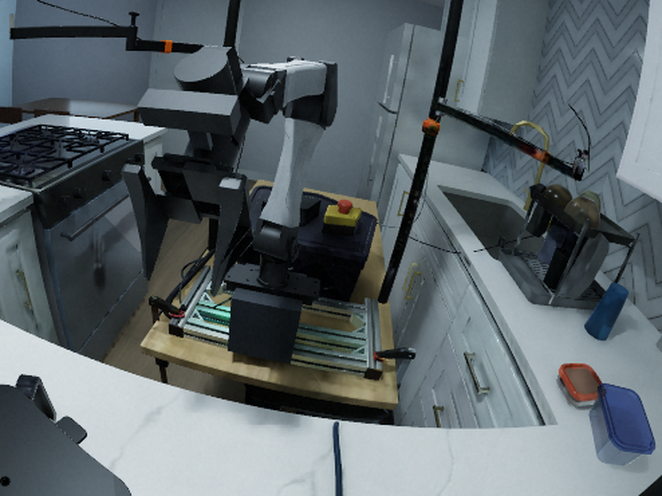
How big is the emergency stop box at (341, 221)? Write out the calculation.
True size ≈ 9.5 cm
Opposite edges: (339, 234), (345, 199)
Size in the image = √((345 − 339)² + (234 − 199)²) = 36 px
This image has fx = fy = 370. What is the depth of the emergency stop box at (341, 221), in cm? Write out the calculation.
Depth = focal length × true size / size in the image = 370 × 9.5 / 36 = 97.6 cm
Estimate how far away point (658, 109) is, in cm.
57.5
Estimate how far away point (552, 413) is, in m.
0.48
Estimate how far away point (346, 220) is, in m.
0.99
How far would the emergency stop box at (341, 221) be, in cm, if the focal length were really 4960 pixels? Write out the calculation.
Depth = focal length × true size / size in the image = 4960 × 9.5 / 36 = 1308.9 cm
